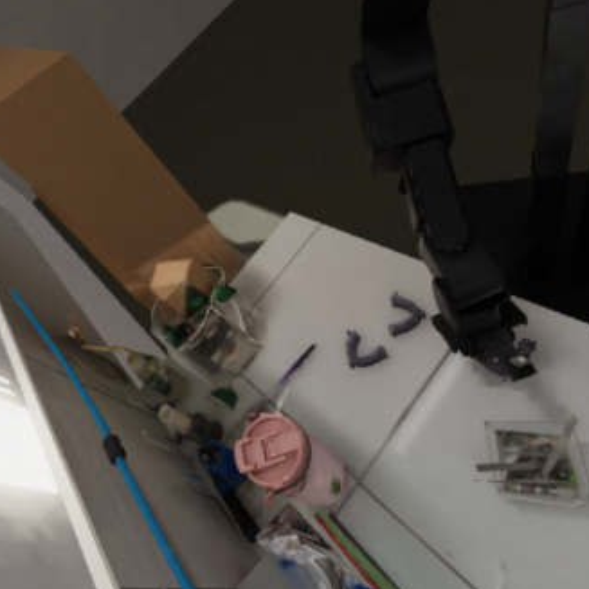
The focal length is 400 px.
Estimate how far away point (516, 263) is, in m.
1.017
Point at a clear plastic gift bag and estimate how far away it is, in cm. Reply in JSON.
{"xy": [224, 328], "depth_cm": 77.1}
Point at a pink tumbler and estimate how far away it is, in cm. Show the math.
Location: (312, 487)
Edges: (310, 504), (324, 444)
Size in the image = √((324 - 310)² + (504 - 444)²) = 62 px
Real size ≈ 9.2 cm
Depth = focal length · real size / size in the image = 400 · 9.2 / 62 = 59.4 cm
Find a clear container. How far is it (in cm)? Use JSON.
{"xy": [561, 490], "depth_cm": 50.8}
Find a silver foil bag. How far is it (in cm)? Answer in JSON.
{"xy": [312, 559], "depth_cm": 43.7}
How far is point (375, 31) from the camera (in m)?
0.546
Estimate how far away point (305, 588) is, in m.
0.423
